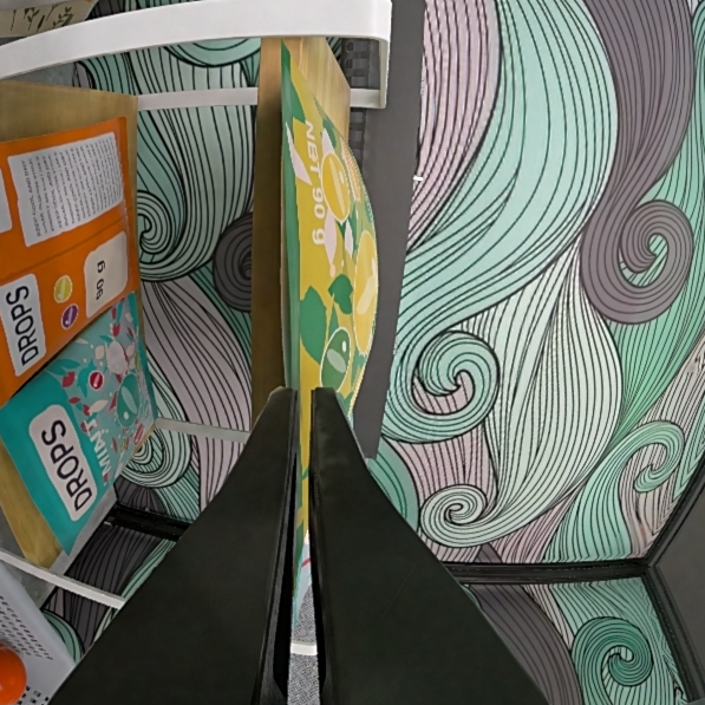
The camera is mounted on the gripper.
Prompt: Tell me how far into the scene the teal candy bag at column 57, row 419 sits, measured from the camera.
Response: roughly 9.2 inches

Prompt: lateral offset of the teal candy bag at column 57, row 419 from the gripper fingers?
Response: left 5.8 inches

